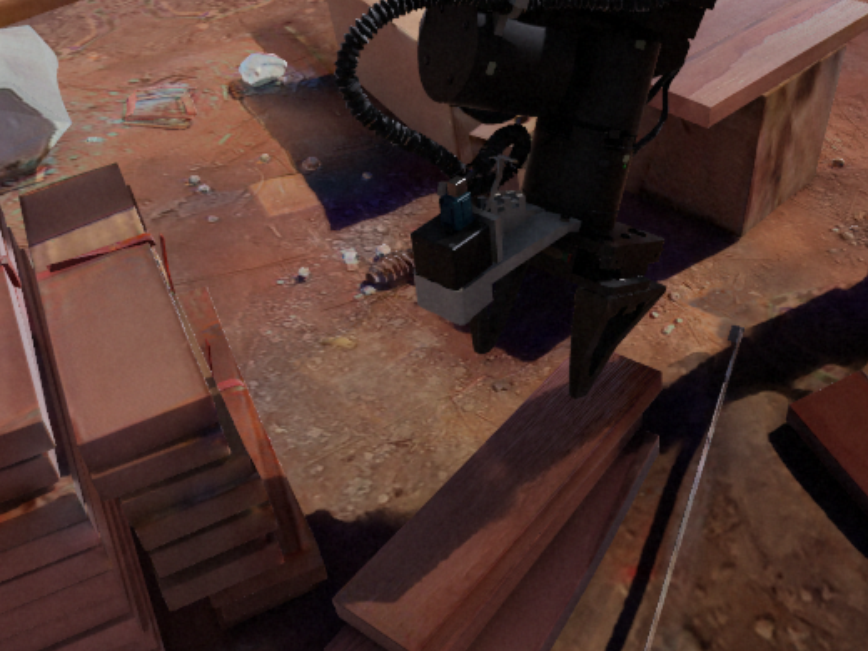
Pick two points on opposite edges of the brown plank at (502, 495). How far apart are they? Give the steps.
True size ≈ 6.7 cm
Opposite edges: (464, 463), (542, 530)
Size in the image = √((542 − 464)² + (530 − 463)²) = 103 px
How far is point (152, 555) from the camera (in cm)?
48.9
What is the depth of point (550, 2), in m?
0.438
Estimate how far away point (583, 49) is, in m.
0.490
